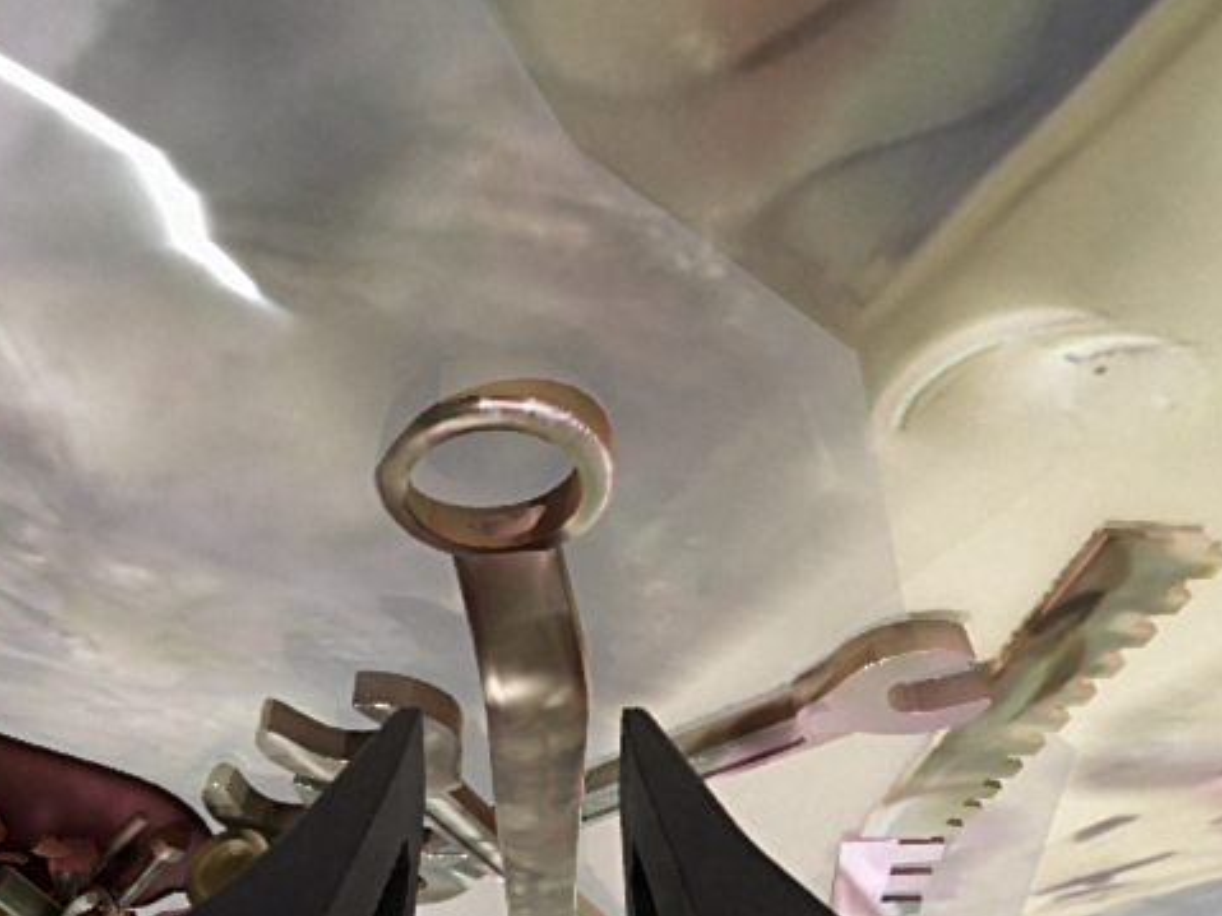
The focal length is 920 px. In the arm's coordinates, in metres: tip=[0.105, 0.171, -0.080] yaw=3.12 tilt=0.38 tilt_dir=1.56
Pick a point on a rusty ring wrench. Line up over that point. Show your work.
Rusty ring wrench: at (539, 667)
Where the gripper would land: (522, 699)
Gap right in the picture ≈ 0.003 m
Gap up in the picture ≈ 0.004 m
Picture right, in the arm's axes = (cos(yaw), sin(yaw)) = (cos(3.12), sin(3.12)) = (-1.000, 0.022)
Picture up, in the arm's axes = (-sin(yaw), cos(yaw)) = (-0.022, -1.000)
Move = gap right · picture right + gap up · picture up = 0.003 · (-1.000, 0.022) + 0.004 · (-0.022, -1.000) = (-0.003, -0.004) m
Target = tip + move = (0.105, 0.171) + (-0.003, -0.004) = (0.102, 0.167) m
Length of the move = √((-0.003)² + (-0.004)²) = 0.005 m
Already lined up (within 0.02 m)? 0.005 < 0.02, so yes
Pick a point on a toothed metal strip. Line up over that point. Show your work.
Toothed metal strip: at (950, 764)
Where the gripper would land: (522, 699)
Gap right in the picture ≈ 0.083 m
Gap up in the picture ≈ -0.067 m
Picture right, in the arm's axes = (cos(yaw), sin(yaw)) = (cos(3.12), sin(3.12)) = (-1.000, 0.022)
Picture up, in the arm's axes = (-sin(yaw), cos(yaw)) = (-0.022, -1.000)
Move = gap right · picture right + gap up · picture up = 0.083 · (-1.000, 0.022) + (-0.067) · (-0.022, -1.000) = (-0.082, 0.069) m
Target = tip + move = (0.105, 0.171) + (-0.082, 0.069) = (0.023, 0.240) m
Length of the move = √((-0.082)² + 0.069²) = 0.107 m
Already lined up (within 0.02 m)? 0.107 ≥ 0.02, so no
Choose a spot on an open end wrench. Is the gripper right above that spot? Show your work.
Open end wrench: at (815, 715)
Where the gripper would land: (522, 699)
Gap right in the picture ≈ 0.050 m
Gap up in the picture ≈ -0.039 m
Picture right, in the arm's axes = (cos(yaw), sin(yaw)) = (cos(3.12), sin(3.12)) = (-1.000, 0.022)
Picture up, in the arm's axes = (-sin(yaw), cos(yaw)) = (-0.022, -1.000)
Move = gap right · picture right + gap up · picture up = 0.050 · (-1.000, 0.022) + (-0.039) · (-0.022, -1.000) = (-0.049, 0.040) m
Target = tip + move = (0.105, 0.171) + (-0.049, 0.040) = (0.056, 0.211) m
Length of the move = √((-0.049)² + 0.040²) = 0.063 m
Lined up (within 0.02 m)? 0.063 ≥ 0.02, so no
